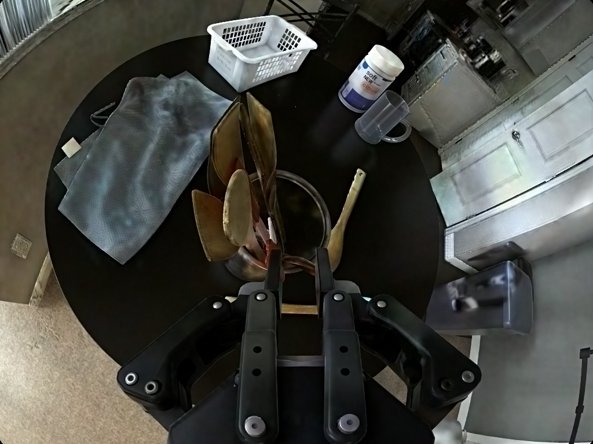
- the surface at x=119, y=286 from fingertips, gripper axes: left: 11.8 inches, down: 6.5 inches, forward: 5.3 inches
- approach-axis distance from the jaw tips to the grey blue cloth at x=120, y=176: 10.2 inches
- L/R of the grey blue cloth w.r.t. gripper: left
- the wooden spoon at x=239, y=236 left or right of hand: left
- left or right from the jaws to the surface at x=191, y=236: left
- distance, fingertips to the surface at x=75, y=199: 17.2 inches
